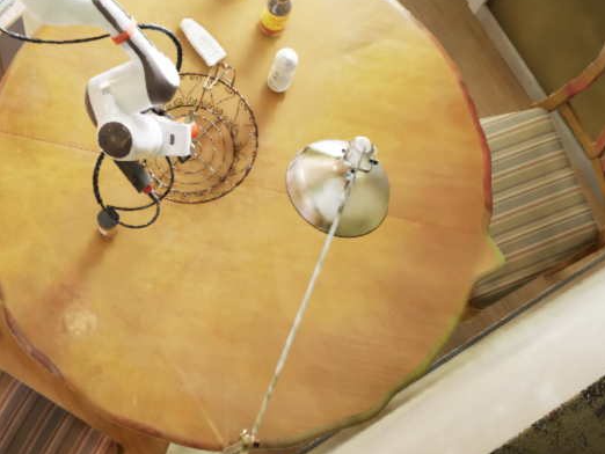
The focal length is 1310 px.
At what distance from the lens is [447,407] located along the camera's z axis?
213.1cm

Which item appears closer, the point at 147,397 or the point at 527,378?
the point at 527,378

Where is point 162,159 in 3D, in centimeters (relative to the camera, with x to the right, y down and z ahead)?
(-32.3, -15.7, 303.9)

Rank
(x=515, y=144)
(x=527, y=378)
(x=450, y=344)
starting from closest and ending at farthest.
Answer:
(x=527, y=378) → (x=515, y=144) → (x=450, y=344)

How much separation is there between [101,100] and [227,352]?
74.0 cm

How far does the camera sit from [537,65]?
3890 millimetres

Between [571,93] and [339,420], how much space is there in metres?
1.092

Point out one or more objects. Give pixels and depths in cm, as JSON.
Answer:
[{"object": "chair", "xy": [530, 182], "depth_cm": 344.3}, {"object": "floor lamp", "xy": [335, 169], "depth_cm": 246.9}, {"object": "white spray bottle", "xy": [288, 56], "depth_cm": 291.4}]

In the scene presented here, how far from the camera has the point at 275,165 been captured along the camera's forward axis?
307.2 cm

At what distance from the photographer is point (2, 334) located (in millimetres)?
3654

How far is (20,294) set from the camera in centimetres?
293.0

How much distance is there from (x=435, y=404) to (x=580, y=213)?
1255mm

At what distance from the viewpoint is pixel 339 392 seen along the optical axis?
298.1cm

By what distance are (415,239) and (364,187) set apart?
63.0 cm

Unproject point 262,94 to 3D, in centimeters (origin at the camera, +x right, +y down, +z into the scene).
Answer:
(-9.4, -31.4, 310.4)

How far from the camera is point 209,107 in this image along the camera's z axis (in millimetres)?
3080

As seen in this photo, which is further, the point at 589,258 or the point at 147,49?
the point at 589,258

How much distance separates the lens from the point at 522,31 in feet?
12.667
